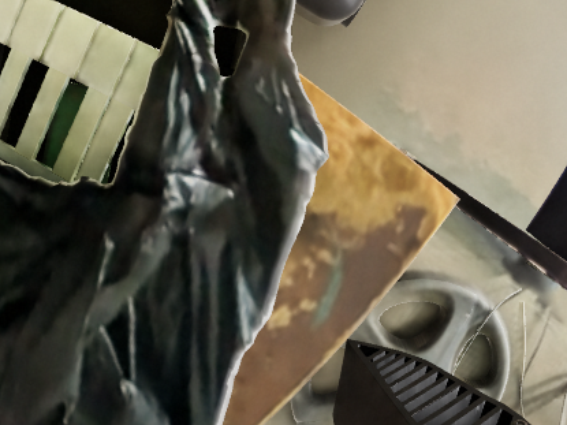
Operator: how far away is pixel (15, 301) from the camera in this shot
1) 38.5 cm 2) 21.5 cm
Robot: 2)
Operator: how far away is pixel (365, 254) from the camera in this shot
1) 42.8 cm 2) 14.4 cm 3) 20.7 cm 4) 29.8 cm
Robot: 4)
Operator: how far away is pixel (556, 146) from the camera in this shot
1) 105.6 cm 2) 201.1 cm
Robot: 1)
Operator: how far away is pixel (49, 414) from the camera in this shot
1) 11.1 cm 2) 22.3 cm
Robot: 2)
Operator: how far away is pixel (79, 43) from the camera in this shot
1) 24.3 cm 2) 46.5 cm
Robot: 1)
